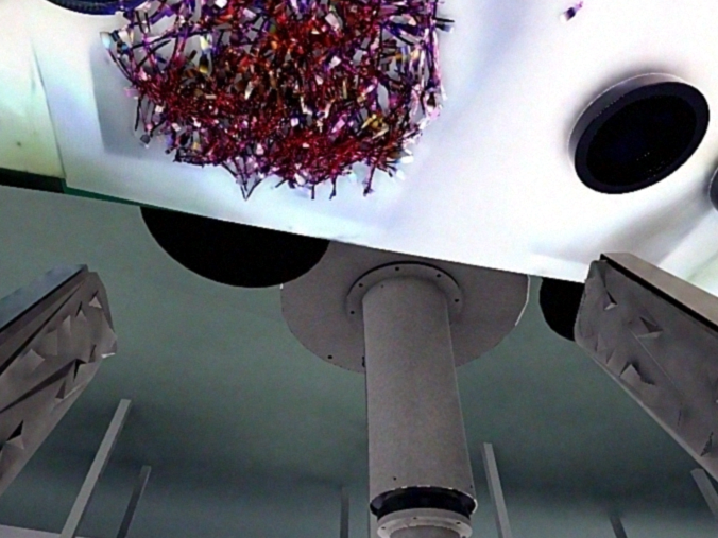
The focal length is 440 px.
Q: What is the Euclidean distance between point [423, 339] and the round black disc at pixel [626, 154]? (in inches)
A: 22.1 in
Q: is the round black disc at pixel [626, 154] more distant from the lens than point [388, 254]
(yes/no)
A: no
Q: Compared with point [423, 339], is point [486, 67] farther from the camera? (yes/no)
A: no
